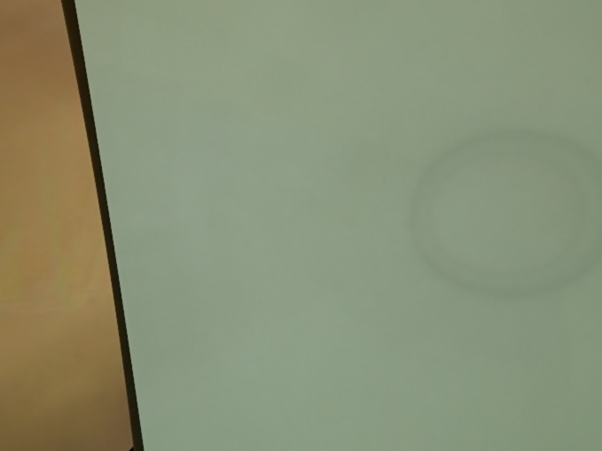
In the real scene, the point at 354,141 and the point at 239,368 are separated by 6 centimeters, point to point.
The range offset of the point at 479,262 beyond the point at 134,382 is 3 centimeters.
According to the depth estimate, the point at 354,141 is 6 centimeters from the camera.
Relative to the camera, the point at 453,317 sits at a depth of 6 centimeters.
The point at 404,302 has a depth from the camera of 7 centimeters.
